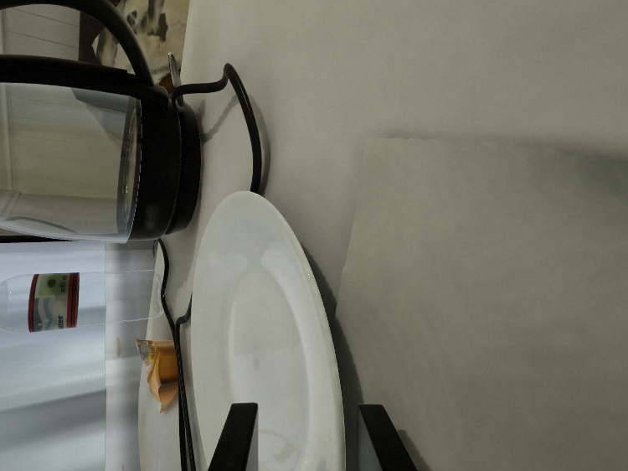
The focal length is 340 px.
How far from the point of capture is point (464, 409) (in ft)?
0.289

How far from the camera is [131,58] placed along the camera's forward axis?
0.237 metres

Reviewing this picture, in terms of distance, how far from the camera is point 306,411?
14.2cm

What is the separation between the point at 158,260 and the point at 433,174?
0.459 meters

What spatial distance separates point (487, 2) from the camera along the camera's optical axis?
0.268 feet

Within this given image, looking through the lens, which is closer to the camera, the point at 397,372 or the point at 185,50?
the point at 397,372

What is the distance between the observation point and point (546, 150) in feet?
0.227

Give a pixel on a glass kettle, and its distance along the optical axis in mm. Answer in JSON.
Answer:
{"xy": [27, 149], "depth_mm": 207}

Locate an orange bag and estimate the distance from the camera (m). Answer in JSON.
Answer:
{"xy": [164, 356], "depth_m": 0.331}

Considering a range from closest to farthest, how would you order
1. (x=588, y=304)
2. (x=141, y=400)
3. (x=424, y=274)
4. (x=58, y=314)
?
1. (x=588, y=304)
2. (x=424, y=274)
3. (x=58, y=314)
4. (x=141, y=400)

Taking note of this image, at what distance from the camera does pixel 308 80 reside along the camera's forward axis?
0.481 feet

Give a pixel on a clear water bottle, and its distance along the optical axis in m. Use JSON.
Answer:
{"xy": [15, 296], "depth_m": 0.326}

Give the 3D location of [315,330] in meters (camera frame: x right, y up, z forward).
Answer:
(0.000, -0.031, 0.115)

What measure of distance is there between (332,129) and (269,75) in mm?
74

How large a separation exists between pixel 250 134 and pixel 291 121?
0.086ft

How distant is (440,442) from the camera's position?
94mm

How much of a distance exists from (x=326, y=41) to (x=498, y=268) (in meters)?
0.110

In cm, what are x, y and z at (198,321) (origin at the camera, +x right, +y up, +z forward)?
(-8.2, -5.9, 23.4)

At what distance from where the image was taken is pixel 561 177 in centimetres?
6.8

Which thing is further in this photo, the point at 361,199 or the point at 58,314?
the point at 58,314
